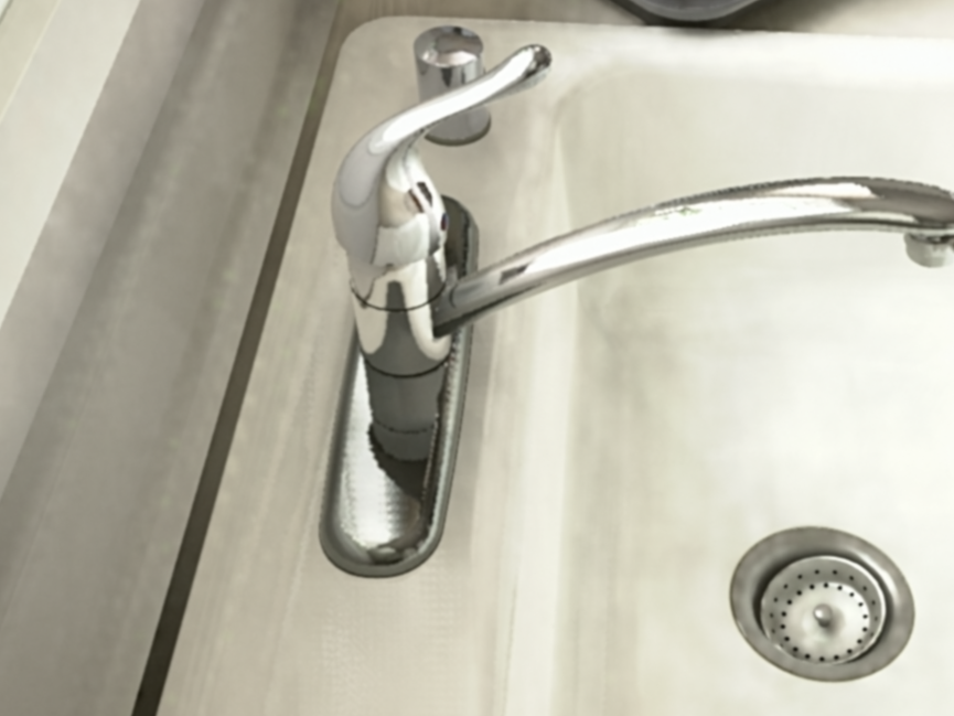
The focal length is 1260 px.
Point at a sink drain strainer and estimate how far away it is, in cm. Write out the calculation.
Position in the image: (816, 610)
Opposite edges: (765, 590), (881, 629)
Size in pixels = √((881 - 765)² + (629 - 590)²) = 122 px
Real size ≈ 7.8 cm
Distance = focal length · real size / size in pixels = 1260 · 7.8 / 122 = 80.6 cm
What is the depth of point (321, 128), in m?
0.753
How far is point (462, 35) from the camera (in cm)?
72.2
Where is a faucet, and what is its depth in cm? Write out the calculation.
Position in the image: (368, 520)
Opposite edges: (380, 578), (412, 263)
Size in pixels = √((412 - 380)² + (578 - 263)²) = 317 px
Real size ≈ 14.0 cm
Distance = focal length · real size / size in pixels = 1260 · 14.0 / 317 = 55.6 cm
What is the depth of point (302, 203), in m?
0.709
